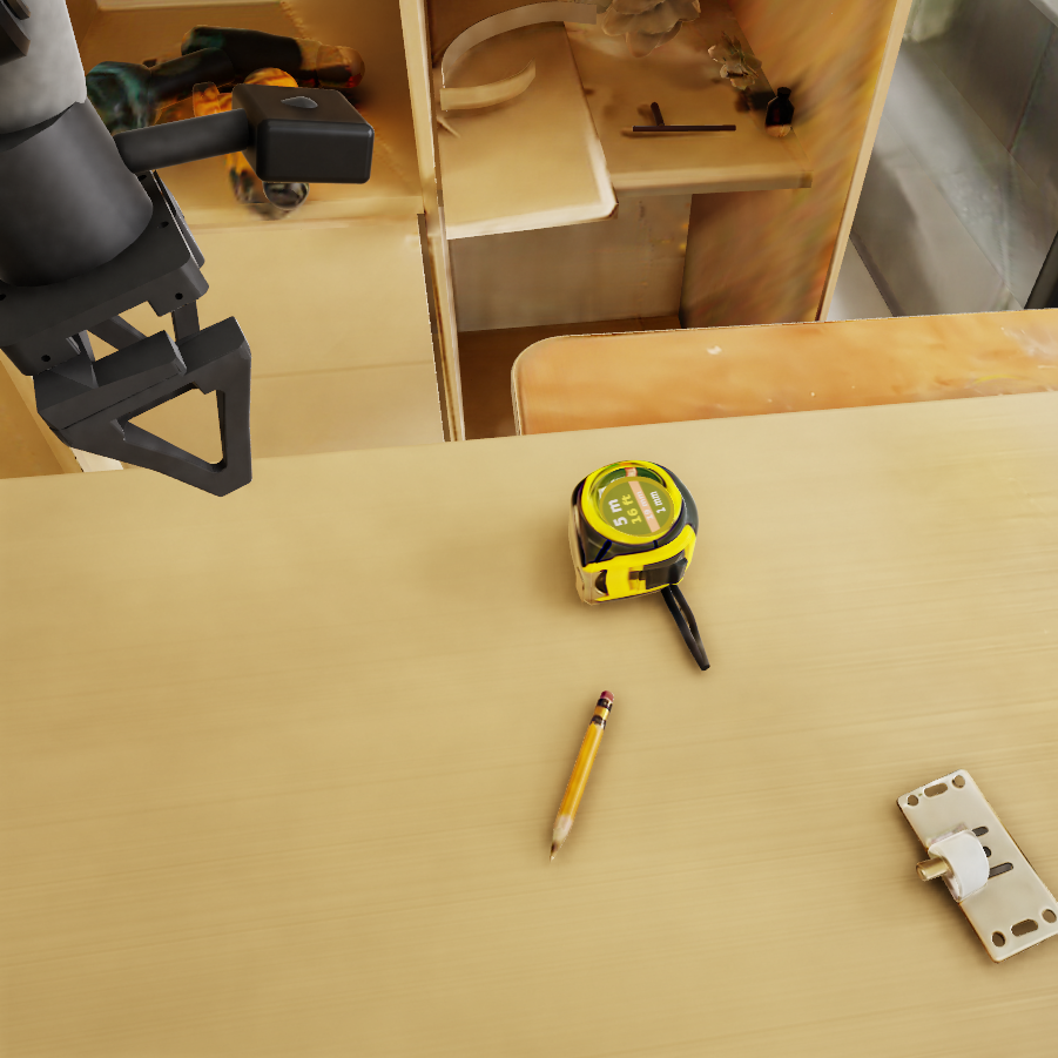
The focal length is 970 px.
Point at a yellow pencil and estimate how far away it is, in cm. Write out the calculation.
Location: (578, 789)
Edges: (550, 862), (608, 690)
Size in pixels = √((608 − 550)² + (862 − 690)²) = 182 px
True size ≈ 8.1 cm
Distance from the camera = focal length × true size / size in pixels = 970 × 8.1 / 182 = 43.2 cm
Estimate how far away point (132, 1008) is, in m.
0.364
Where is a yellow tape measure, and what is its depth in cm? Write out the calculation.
Location: (625, 501)
Edges: (575, 572), (690, 563)
Size in pixels = √((690 − 575)² + (572 − 563)²) = 115 px
True size ≈ 5.7 cm
Distance from the camera = focal length × true size / size in pixels = 970 × 5.7 / 115 = 48.1 cm
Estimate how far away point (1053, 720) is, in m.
0.459
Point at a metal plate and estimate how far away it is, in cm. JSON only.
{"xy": [1008, 891], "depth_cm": 39.9}
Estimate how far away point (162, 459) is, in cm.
35.4
